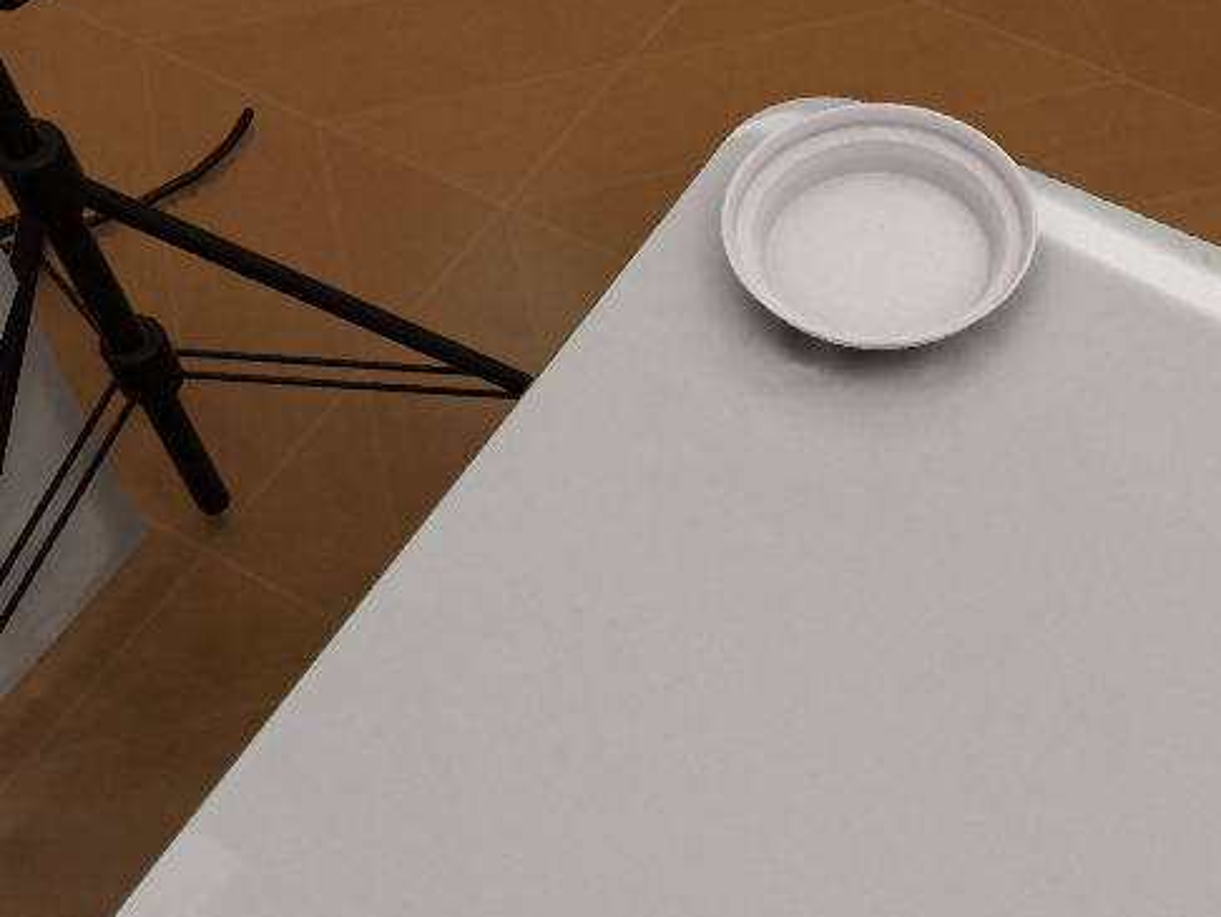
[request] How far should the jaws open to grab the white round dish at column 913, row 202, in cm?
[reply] approx. 9.2 centimeters
